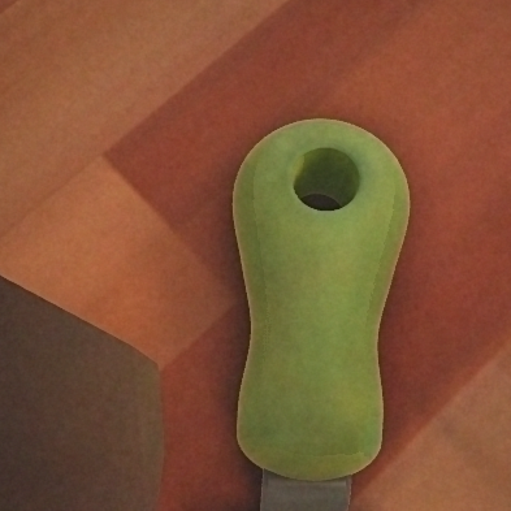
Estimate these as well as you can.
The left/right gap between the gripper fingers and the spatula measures 0.2 cm left.
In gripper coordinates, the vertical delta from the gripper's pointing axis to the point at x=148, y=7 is 1.9 cm up.
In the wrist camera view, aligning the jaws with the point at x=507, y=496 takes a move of 2.2 cm right and 3.1 cm down.
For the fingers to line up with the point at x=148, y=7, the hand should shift 2.8 cm left.
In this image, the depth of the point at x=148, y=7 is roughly 15.5 cm.
